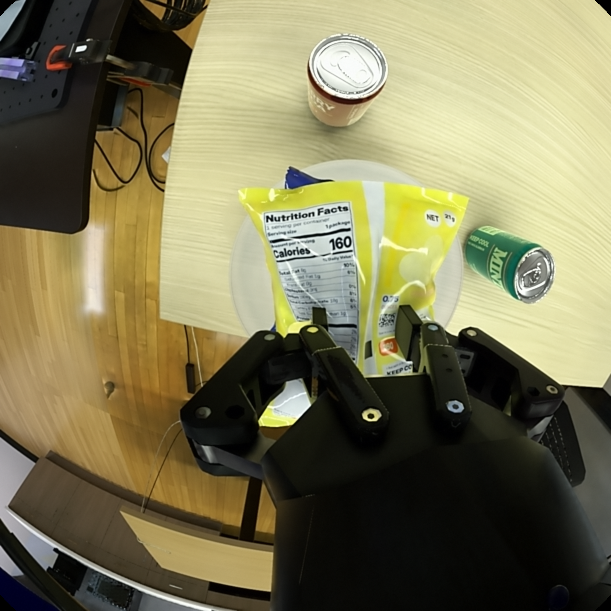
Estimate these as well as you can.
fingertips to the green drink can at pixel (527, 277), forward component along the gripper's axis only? 44 mm
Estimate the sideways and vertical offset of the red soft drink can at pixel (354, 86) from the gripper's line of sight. right 3 mm, then up 145 mm
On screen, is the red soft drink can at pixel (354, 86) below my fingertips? no
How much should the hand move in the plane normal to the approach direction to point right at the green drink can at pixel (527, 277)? right 169 mm, then up 12 mm
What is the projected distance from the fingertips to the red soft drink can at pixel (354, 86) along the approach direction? 49 mm
